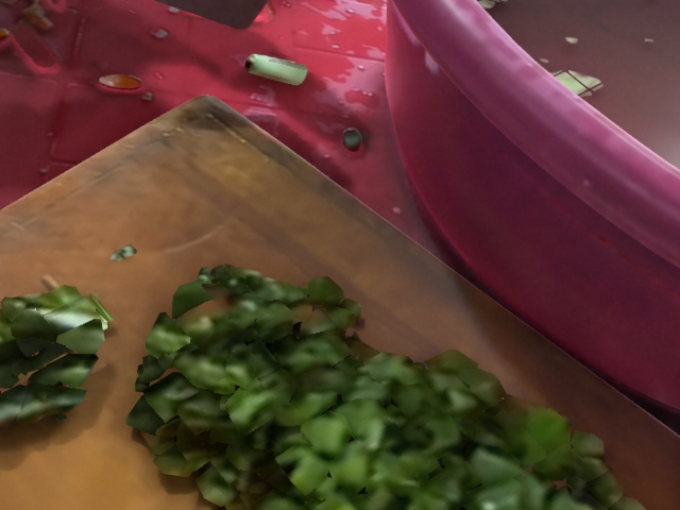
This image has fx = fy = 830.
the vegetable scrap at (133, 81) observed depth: 345 millimeters.
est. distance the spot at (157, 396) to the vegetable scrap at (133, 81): 172 millimeters.
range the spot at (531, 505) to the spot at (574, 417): 48 millimeters.
